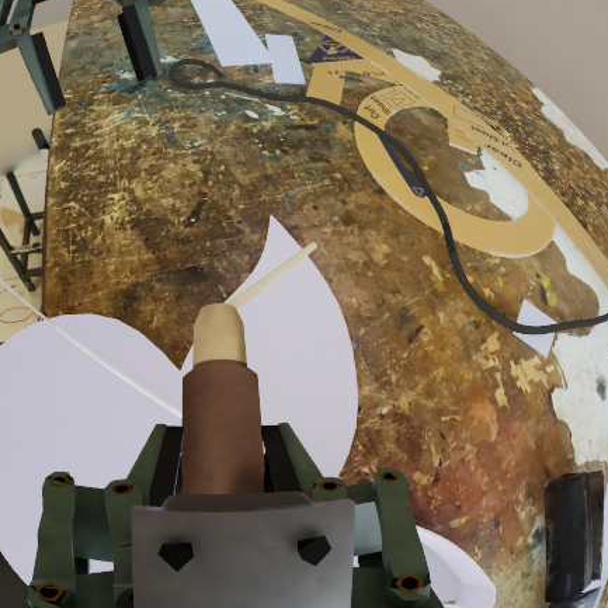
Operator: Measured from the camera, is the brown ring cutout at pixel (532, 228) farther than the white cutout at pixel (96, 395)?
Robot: Yes.
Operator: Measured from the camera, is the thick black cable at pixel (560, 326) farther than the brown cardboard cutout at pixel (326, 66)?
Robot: No.
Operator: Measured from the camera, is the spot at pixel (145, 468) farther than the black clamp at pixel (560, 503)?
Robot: No.
